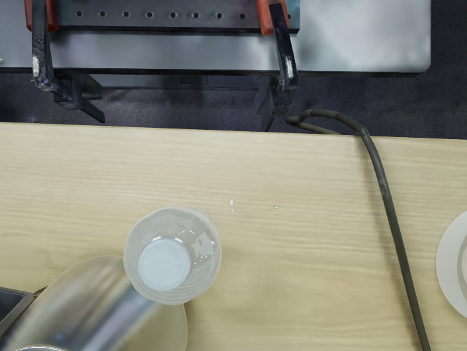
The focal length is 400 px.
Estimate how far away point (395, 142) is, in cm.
40.9
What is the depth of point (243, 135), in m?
0.405
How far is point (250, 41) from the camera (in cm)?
44.9
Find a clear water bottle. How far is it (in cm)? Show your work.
Position in the image: (200, 226)
Endpoints: (172, 206), (172, 305)
Apparent size = 305 − 206 = 99 px
Actual size ≈ 6.1 cm
Depth = focal length × actual size / apparent size = 400 × 6.1 / 99 = 24.6 cm
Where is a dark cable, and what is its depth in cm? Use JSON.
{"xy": [372, 149], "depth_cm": 38.8}
